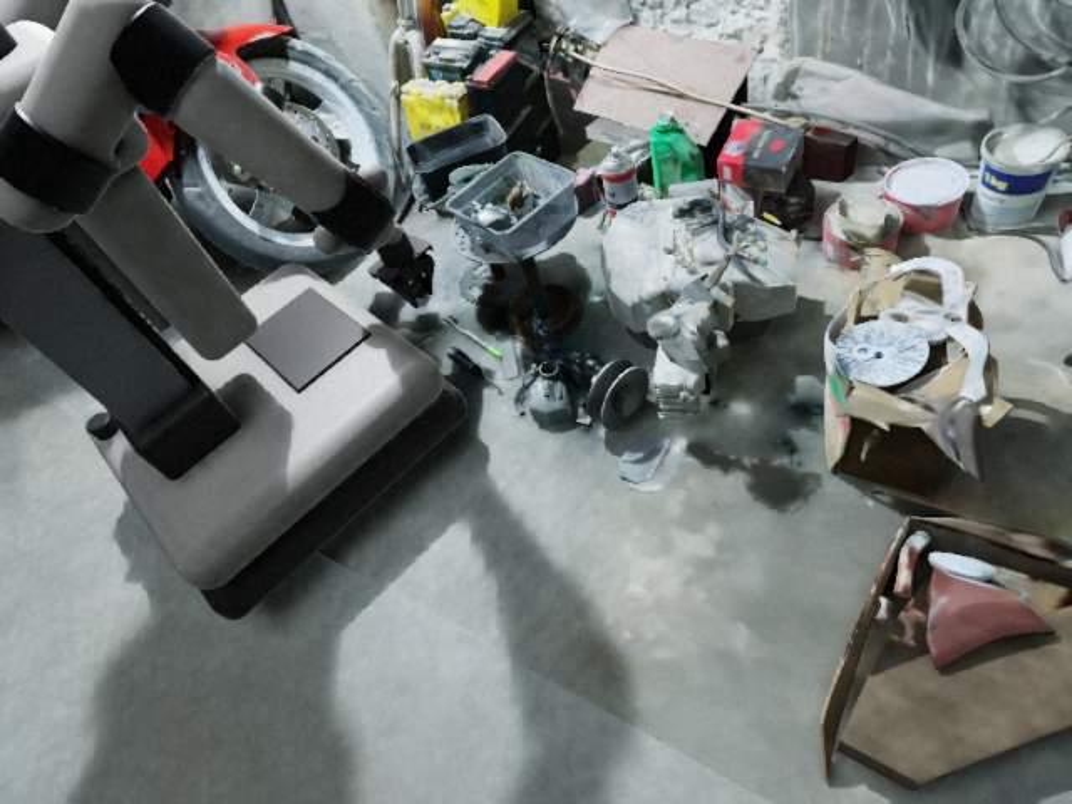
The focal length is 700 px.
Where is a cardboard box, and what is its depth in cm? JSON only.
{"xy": [932, 406], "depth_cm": 84.3}
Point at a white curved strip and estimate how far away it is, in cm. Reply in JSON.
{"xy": [955, 285], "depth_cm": 90.3}
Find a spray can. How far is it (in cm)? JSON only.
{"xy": [617, 181], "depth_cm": 128.9}
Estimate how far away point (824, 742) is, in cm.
79.2
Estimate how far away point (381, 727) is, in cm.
95.6
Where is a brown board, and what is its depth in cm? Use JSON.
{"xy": [709, 61], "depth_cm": 139.0}
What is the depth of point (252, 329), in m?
1.001
